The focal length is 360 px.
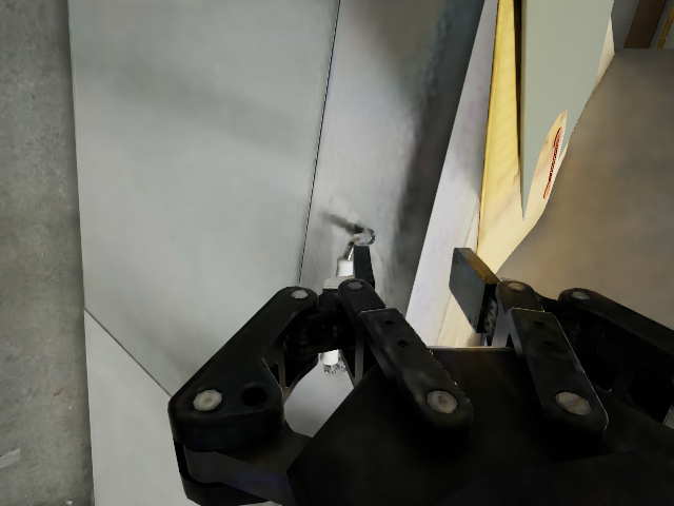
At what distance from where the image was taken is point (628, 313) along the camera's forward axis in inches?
4.25

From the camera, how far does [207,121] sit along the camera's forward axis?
0.430 meters

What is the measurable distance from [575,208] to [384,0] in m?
0.267

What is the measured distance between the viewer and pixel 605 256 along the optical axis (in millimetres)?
326

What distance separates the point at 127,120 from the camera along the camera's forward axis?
55.2cm

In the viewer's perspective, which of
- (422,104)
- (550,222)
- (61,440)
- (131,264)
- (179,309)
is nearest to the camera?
(422,104)

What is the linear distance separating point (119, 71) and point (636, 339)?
673mm

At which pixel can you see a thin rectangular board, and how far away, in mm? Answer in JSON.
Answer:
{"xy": [549, 60], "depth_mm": 217}

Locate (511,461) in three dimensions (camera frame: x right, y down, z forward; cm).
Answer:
(3.2, 3.8, 6.6)

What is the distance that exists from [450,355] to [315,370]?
0.303m

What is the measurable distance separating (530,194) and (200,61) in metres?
0.381

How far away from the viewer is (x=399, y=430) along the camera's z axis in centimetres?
7.2

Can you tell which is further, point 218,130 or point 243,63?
point 218,130

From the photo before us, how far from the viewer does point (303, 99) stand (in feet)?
1.101

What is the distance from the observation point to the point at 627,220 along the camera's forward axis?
342mm

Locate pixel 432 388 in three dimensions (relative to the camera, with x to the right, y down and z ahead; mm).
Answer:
(19, 27, 74)

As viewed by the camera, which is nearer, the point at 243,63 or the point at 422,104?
the point at 422,104

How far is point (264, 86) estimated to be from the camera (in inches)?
14.33
